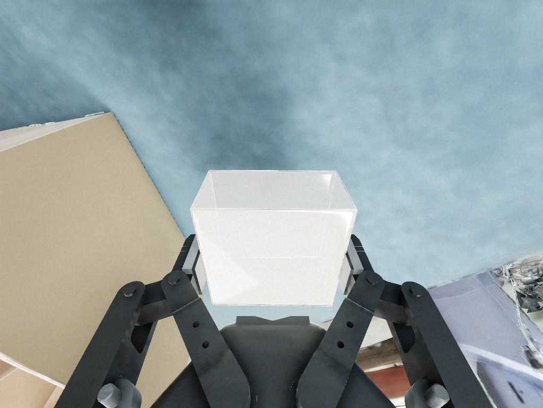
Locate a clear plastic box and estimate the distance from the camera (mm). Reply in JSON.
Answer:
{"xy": [244, 240], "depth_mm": 122}

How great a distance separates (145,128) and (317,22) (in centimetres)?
15.8

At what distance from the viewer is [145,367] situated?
0.570 ft

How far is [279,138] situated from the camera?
20.1cm

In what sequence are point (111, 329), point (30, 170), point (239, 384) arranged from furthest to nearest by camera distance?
point (30, 170)
point (111, 329)
point (239, 384)

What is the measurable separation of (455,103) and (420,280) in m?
0.232

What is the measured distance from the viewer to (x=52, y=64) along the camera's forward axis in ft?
0.561

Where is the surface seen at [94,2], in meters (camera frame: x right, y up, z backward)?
(-0.117, 0.133, -0.151)

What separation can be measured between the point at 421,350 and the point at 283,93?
17.7 centimetres

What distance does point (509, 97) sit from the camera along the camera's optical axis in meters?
0.180

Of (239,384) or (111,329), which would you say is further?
(111,329)

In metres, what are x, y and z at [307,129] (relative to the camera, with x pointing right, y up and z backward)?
(0.031, 0.064, -0.196)

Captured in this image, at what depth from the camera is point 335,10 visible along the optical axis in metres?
0.152

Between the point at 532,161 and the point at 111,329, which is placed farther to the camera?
the point at 532,161

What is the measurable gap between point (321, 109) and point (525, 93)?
158 millimetres

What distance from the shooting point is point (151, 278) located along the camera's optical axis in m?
0.200

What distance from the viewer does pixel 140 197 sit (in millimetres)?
206

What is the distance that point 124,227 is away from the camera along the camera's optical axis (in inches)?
7.10
